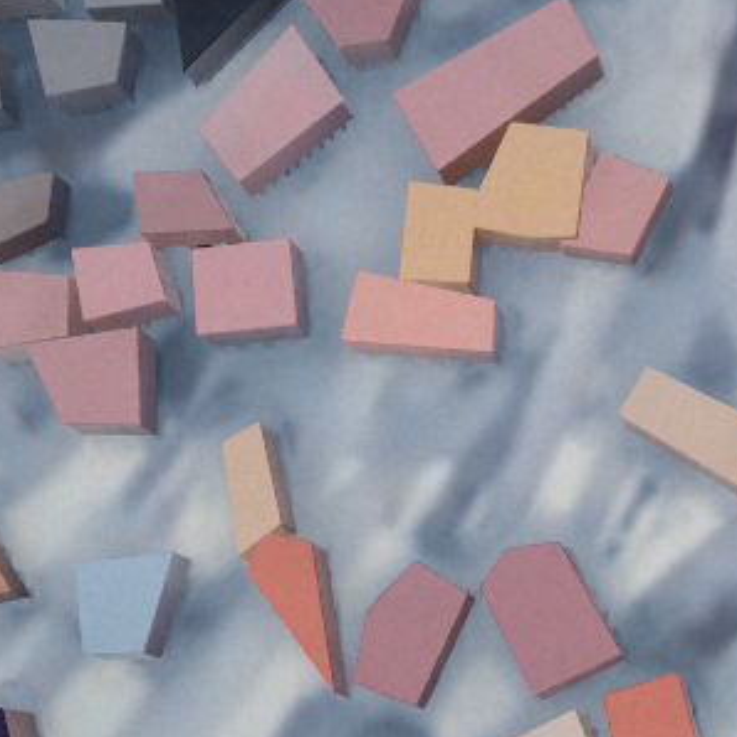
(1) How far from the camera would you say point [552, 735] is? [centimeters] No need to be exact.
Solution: 16 centimeters
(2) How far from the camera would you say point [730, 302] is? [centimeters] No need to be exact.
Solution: 17 centimeters
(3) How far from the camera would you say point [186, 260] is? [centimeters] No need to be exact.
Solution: 19 centimeters
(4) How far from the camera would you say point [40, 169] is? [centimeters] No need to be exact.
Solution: 21 centimeters
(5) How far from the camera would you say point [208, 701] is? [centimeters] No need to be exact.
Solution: 17 centimeters
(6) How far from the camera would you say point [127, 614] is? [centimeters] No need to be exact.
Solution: 18 centimeters
